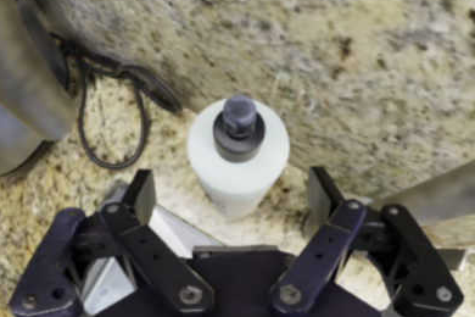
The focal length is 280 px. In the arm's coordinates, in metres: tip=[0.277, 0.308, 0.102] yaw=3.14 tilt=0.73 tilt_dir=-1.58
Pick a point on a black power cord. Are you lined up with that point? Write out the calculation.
Black power cord: pixel (68, 51)
Spot straight below the gripper: (232, 178)
Gap right in the image ≈ -0.265 m
Gap up in the image ≈ 0.229 m
Image right, in the arm's axes = (cos(yaw), sin(yaw)) = (cos(3.14), sin(3.14)) = (-1.000, 0.002)
Image up, in the arm's axes = (-sin(yaw), cos(yaw)) = (-0.002, -1.000)
Move = gap right × image right + gap up × image up = -0.265 × (-1.000, 0.002) + 0.229 × (-0.002, -1.000) = (0.265, -0.230) m
Goal = tip + move = (0.277, 0.308) + (0.265, -0.230) = (0.542, 0.078) m
Distance to move = √(0.265² + (-0.230)²) = 0.351 m
Lined up (within 0.02 m)? 0.351 ≥ 0.02, so no
